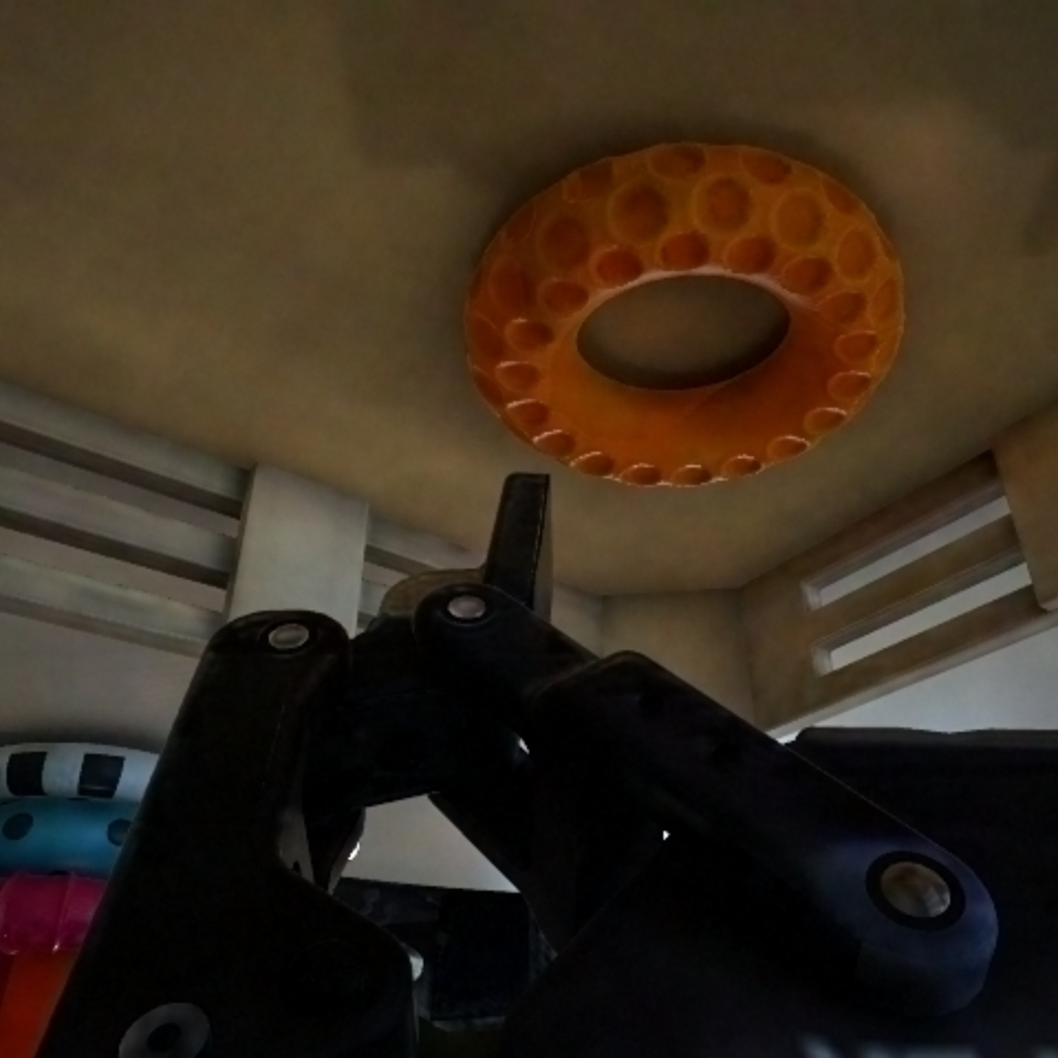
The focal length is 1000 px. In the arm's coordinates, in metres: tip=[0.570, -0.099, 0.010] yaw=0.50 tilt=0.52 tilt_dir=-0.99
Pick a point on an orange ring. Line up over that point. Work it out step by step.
Orange ring: at (655, 210)
Spot straight below the gripper: (764, 252)
Error right in the image ≈ -0.024 m
Error up in the image ≈ 0.027 m
Image right, in the arm's axes = (cos(yaw), sin(yaw)) = (cos(0.50), sin(0.50)) = (0.878, 0.479)
Image up, in the arm's axes = (-sin(yaw), cos(yaw)) = (-0.479, 0.878)
Move = error right × image right + error up × image up = -0.024 × (0.878, 0.479) + 0.027 × (-0.479, 0.878) = (-0.034, 0.012) m
New position = tip + move = (0.570, -0.099) + (-0.034, 0.012) = (0.536, -0.087) m
Length of the move = √((-0.034)² + 0.012²) = 0.036 m
Lined up before the move (within 0.02 m)? 0.036 ≥ 0.02, so no
